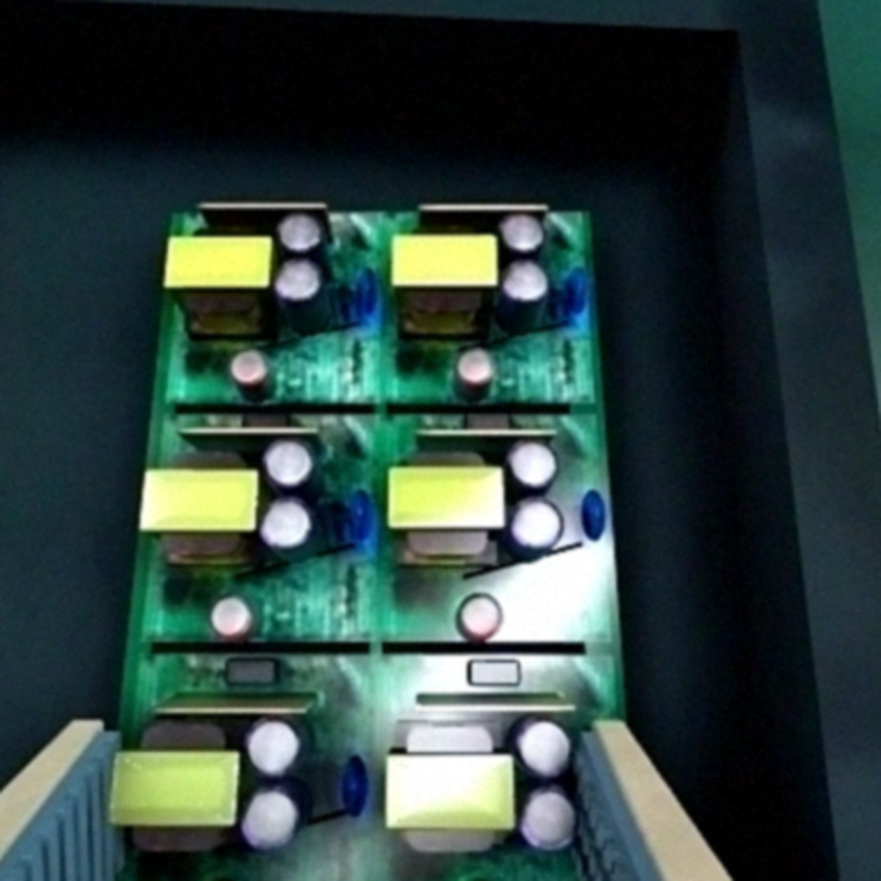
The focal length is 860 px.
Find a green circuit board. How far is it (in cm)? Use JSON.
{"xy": [468, 495], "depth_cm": 12.7}
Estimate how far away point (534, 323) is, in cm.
14.6
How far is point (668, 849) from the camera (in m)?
0.090
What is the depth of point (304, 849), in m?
0.125
